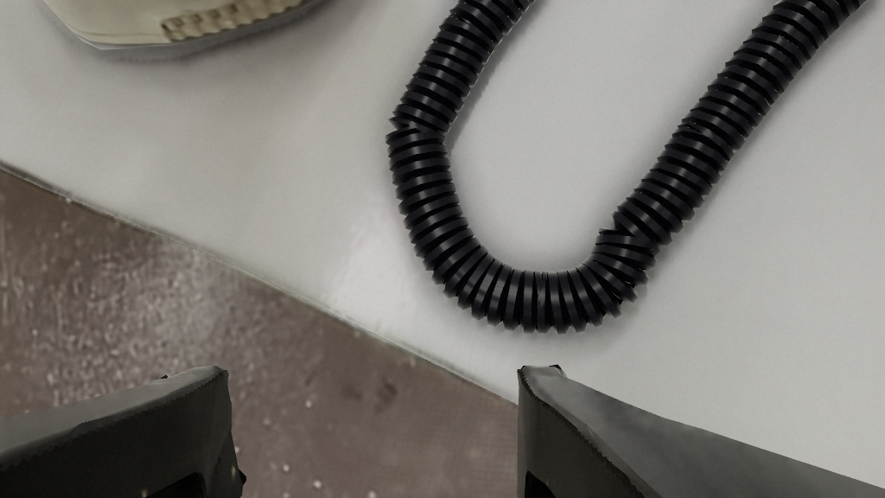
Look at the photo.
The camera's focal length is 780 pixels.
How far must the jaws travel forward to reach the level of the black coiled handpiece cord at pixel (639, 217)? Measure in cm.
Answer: That'd be 9.4 cm.
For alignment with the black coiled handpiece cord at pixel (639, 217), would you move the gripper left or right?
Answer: Easy: right.
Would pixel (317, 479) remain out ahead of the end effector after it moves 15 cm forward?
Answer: No
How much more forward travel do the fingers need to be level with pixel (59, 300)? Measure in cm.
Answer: 11.3 cm or so.
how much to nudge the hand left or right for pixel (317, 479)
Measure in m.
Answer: 0.024 m left to line up with pixel (317, 479).
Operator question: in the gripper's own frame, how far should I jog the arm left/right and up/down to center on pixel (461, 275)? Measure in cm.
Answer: You'd move 1.3 cm right and 1.8 cm down.
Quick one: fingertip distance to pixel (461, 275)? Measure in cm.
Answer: Distance is 9.6 cm.
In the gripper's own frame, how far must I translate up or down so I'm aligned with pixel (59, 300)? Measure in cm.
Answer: You'd move 3.3 cm down.
